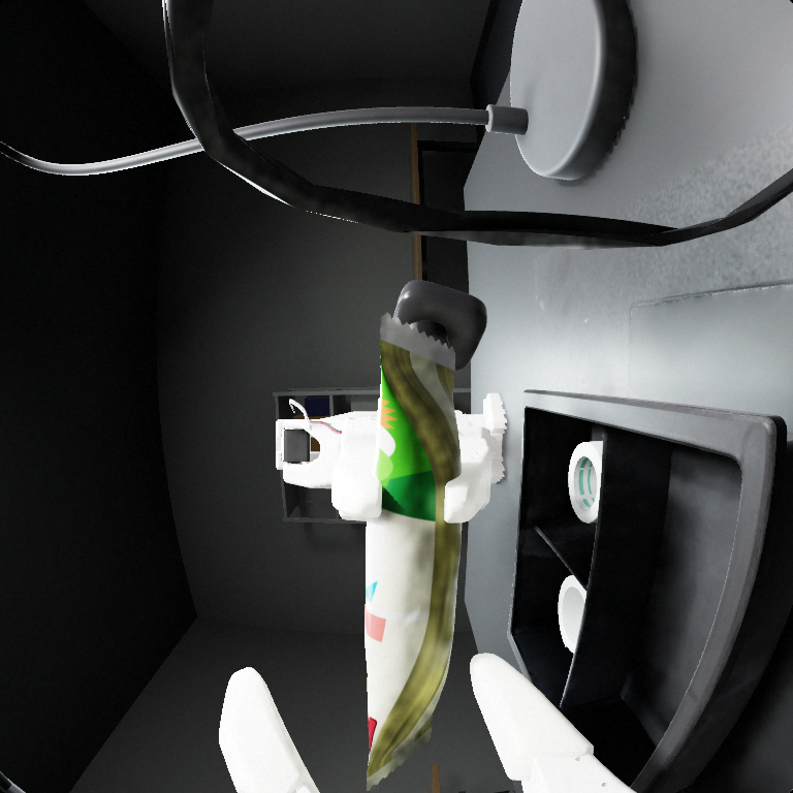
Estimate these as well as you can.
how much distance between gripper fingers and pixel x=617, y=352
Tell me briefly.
My estimate: 17.7 cm.
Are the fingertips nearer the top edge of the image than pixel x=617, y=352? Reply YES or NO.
NO.
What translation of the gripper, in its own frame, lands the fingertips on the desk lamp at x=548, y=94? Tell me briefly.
It's 8.7 cm right, 24.8 cm up and 13.0 cm forward.
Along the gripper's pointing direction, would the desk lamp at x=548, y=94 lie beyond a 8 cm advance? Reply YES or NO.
YES
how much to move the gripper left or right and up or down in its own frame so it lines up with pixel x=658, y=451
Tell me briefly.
Go 10.2 cm right and 5.1 cm up.
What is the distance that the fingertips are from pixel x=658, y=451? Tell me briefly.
Something like 12.3 cm.
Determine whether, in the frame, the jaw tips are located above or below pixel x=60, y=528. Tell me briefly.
In the frame, the jaw tips are below pixel x=60, y=528.
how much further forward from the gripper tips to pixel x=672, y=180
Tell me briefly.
About 5.4 cm along the axis.
